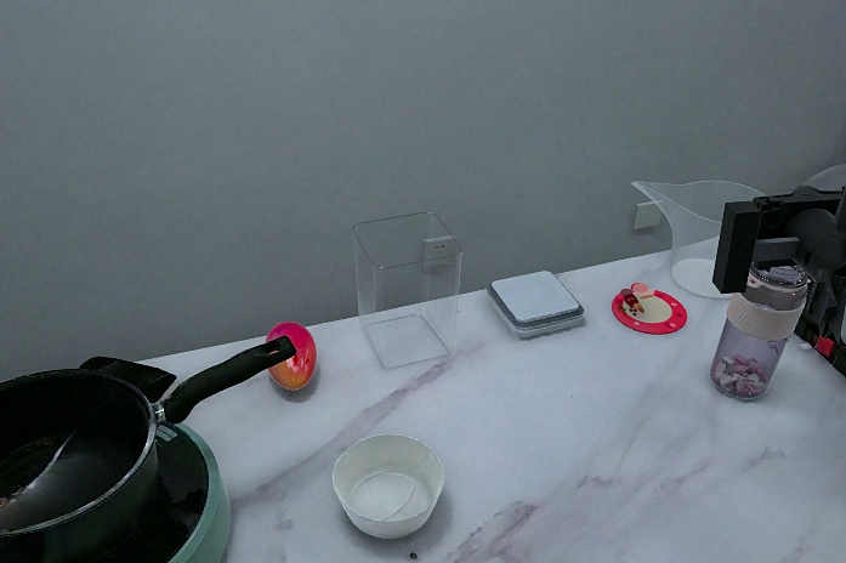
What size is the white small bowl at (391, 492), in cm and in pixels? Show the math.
Physical size: about 11.6 cm
Edges: (343, 508), (439, 459)
Size in pixels = sqrt((439 - 343)^2 + (508 - 459)^2) = 108 px
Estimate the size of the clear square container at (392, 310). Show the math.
Physical size: about 20.4 cm
Edges: (405, 214), (416, 366)
Size in pixels = sqrt((416 - 405)^2 + (366 - 214)^2) = 152 px
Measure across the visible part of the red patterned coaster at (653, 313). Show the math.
Physical size: about 11.2 cm
Edges: (615, 296), (683, 326)
Size in pixels = sqrt((683 - 615)^2 + (326 - 296)^2) = 74 px
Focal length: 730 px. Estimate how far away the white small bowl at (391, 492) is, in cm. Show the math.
Depth = focal length * physical size / size in pixels = 730 * 11.6 / 108 = 78.4 cm
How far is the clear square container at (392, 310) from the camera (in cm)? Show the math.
Depth = focal length * physical size / size in pixels = 730 * 20.4 / 152 = 98.0 cm
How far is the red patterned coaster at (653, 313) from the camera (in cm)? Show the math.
Depth = focal length * physical size / size in pixels = 730 * 11.2 / 74 = 110.5 cm
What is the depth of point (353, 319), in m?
1.066
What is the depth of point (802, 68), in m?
2.096
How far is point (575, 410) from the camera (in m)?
0.929
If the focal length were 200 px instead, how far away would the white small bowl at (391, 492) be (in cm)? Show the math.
Depth = focal length * physical size / size in pixels = 200 * 11.6 / 108 = 21.5 cm
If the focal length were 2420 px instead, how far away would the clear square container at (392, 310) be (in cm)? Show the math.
Depth = focal length * physical size / size in pixels = 2420 * 20.4 / 152 = 324.8 cm
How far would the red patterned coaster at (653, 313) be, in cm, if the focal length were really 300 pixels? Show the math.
Depth = focal length * physical size / size in pixels = 300 * 11.2 / 74 = 45.4 cm
